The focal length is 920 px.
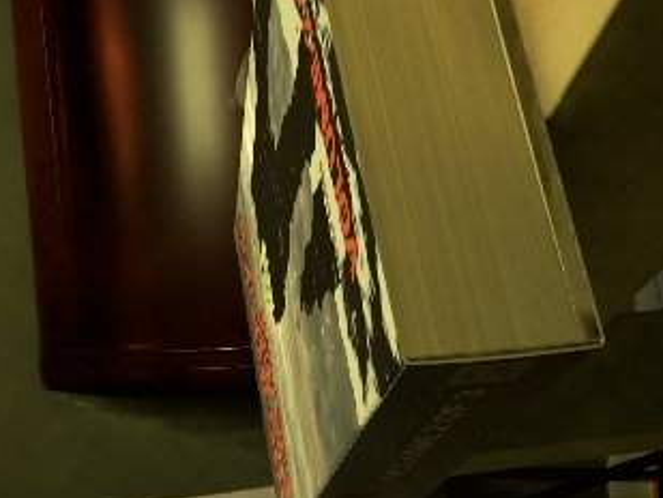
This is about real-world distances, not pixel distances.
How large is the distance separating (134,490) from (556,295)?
75.04 inches

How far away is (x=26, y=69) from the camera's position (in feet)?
5.707

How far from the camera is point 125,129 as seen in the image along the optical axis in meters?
1.613

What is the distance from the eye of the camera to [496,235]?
127mm

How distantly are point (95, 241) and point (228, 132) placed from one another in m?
0.322

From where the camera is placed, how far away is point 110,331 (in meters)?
1.655

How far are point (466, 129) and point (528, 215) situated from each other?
0.052ft

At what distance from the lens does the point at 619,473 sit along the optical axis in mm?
1740

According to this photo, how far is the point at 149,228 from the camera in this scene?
1.608 metres

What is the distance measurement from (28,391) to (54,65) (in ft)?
2.147

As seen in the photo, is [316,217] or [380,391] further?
[316,217]

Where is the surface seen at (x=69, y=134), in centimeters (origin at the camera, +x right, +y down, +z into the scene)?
(-47.2, -20.6, 167.2)

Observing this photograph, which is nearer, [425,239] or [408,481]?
[425,239]

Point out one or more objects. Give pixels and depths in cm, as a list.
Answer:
- thick paperback book [378, 84]: 13.6 cm

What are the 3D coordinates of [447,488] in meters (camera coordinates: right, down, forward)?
(0.196, 0.406, 1.556)

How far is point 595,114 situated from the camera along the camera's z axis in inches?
5.41

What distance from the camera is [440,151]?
0.132 metres
